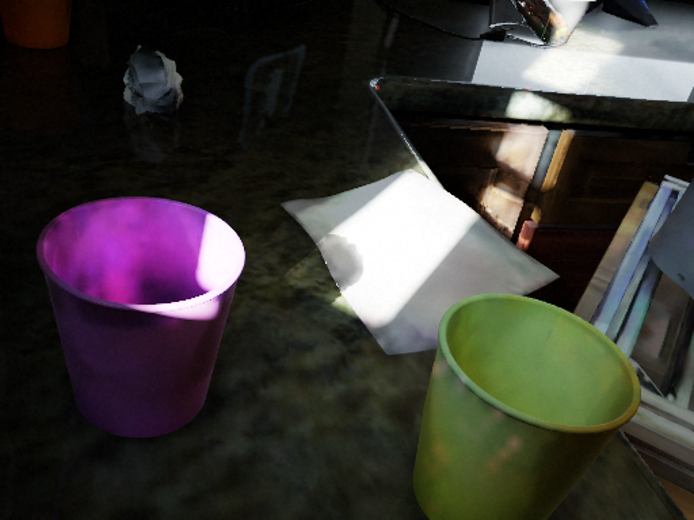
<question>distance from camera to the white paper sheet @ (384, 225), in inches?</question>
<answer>20.5</answer>
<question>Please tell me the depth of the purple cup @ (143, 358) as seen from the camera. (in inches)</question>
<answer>11.4</answer>
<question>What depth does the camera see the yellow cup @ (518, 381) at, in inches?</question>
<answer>13.1</answer>
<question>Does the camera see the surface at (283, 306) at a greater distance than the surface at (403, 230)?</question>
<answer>No</answer>
